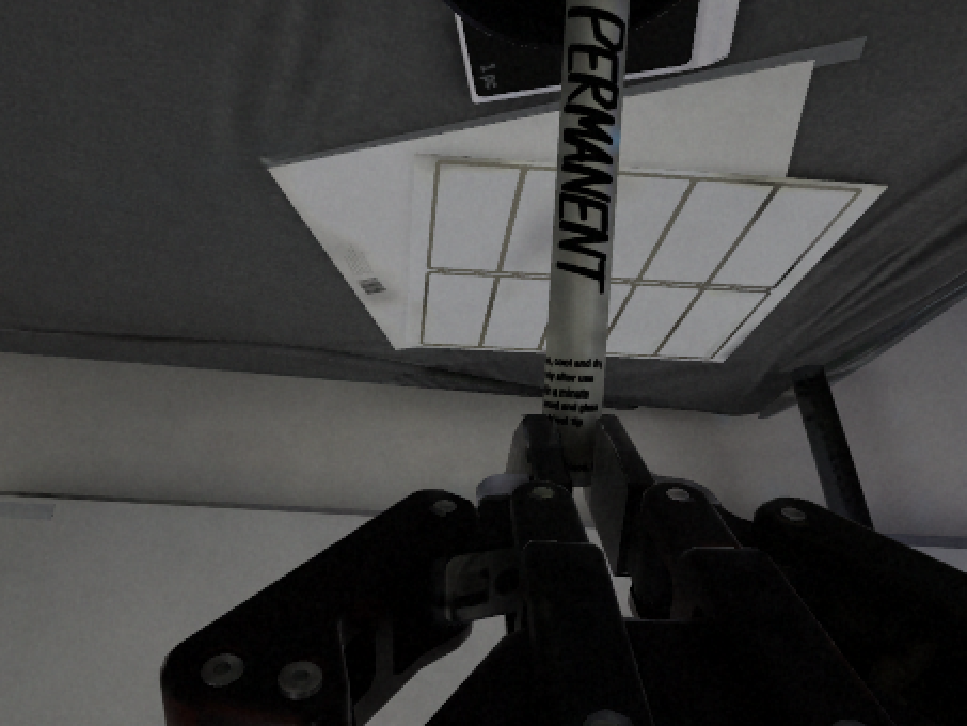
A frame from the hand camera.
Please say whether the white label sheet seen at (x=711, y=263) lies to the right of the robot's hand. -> Yes.
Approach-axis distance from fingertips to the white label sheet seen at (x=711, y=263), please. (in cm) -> About 31.0 cm.
